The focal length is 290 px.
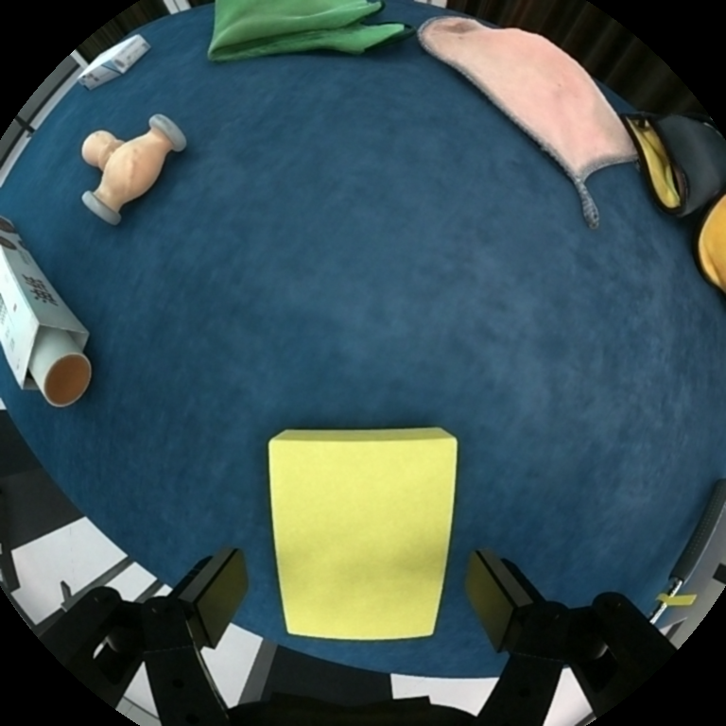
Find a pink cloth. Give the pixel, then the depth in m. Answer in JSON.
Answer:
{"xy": [516, 68], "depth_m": 0.114}

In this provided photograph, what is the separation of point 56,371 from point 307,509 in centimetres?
18.2

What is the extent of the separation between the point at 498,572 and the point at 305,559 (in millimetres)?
70

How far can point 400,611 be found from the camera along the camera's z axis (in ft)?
0.303

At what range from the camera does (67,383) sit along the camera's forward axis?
115 mm

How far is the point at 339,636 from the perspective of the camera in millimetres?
91

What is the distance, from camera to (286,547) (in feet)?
0.309

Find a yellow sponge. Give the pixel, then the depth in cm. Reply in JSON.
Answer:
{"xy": [340, 582], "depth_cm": 9.3}

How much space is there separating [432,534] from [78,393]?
20.1cm

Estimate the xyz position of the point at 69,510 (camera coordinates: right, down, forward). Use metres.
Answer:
(-0.460, 0.232, 0.250)

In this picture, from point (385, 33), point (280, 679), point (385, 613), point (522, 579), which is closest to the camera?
point (522, 579)

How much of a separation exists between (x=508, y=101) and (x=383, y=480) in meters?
0.244

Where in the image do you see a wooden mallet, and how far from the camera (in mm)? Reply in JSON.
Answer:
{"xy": [135, 163], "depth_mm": 102}

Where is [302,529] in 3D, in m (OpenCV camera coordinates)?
(-0.022, 0.061, 0.095)

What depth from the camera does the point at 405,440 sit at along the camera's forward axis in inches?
3.84

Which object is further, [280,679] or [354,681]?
[354,681]

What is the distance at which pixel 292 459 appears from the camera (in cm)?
9.6

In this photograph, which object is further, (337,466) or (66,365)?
(66,365)

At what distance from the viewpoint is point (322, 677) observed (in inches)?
6.93

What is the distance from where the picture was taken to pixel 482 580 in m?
0.074
